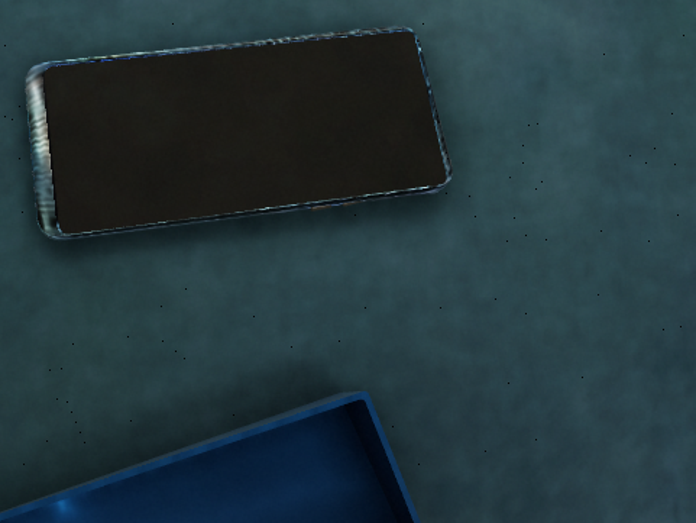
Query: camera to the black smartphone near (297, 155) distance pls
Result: about 30.1 centimetres
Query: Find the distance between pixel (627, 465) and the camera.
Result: about 32.4 centimetres
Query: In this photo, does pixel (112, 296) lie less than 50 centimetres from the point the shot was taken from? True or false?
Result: true
